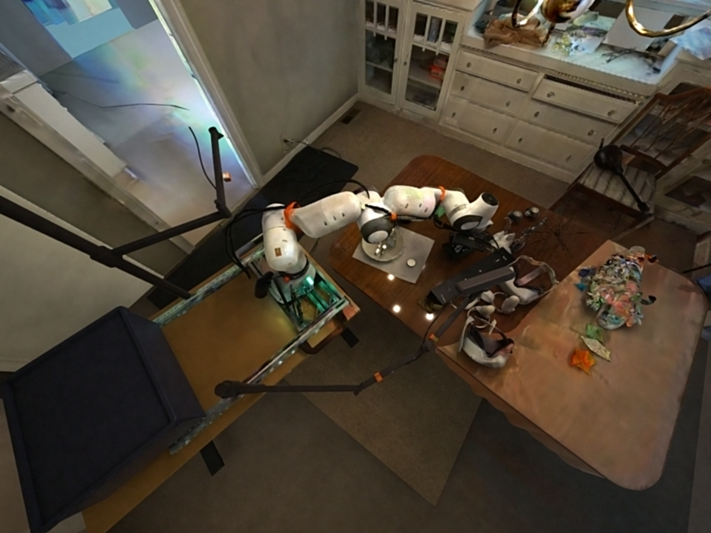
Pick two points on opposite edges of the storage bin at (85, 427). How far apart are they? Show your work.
Physical size ≈ 51.7 cm
Opposite edges: (45, 352), (128, 481)
Size in the image = √((128 - 45)² + (481 - 352)²) = 153 px
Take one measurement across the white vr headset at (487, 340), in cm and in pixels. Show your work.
Physical size ≈ 18.6 cm
Opposite edges: (480, 363), (494, 319)
Size in the image = √((494 - 480)² + (363 - 319)²) = 46 px
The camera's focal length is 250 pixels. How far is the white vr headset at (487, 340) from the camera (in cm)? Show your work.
Depth = focal length · physical size / size in the image = 250 · 18.6 / 46 = 101.1 cm
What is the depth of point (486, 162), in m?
2.645
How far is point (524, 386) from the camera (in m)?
1.017
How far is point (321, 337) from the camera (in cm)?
109.0
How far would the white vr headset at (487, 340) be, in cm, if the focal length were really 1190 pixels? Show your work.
Depth = focal length · physical size / size in the image = 1190 · 18.6 / 46 = 481.2 cm
